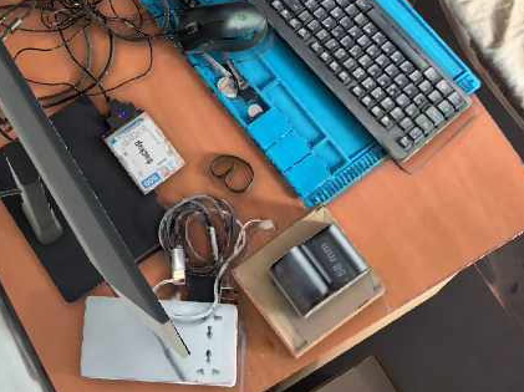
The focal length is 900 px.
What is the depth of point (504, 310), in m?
1.887
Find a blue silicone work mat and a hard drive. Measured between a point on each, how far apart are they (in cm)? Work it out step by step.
Blue silicone work mat: at (337, 146), depth ≈ 122.2 cm
Hard drive: at (133, 146), depth ≈ 121.7 cm
Offset in the image plane ≈ 27.7 cm
Depth offset = 122.2 - 121.7 = 0.5 cm
Distance = √(offset in the image plane² + depth offset²) = √(27.7² + 0.5²) = 27.7 cm
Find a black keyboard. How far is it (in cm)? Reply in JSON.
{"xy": [391, 70], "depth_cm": 123.6}
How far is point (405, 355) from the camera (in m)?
1.860
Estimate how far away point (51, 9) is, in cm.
129.4
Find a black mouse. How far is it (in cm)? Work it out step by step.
Pixel: (212, 19)
Opposite edges: (176, 27), (267, 25)
Apparent size = √((267 - 176)² + (27 - 25)²) = 91 px
True size ≈ 12.7 cm
Distance = focal length · true size / apparent size = 900 · 12.7 / 91 = 125.6 cm
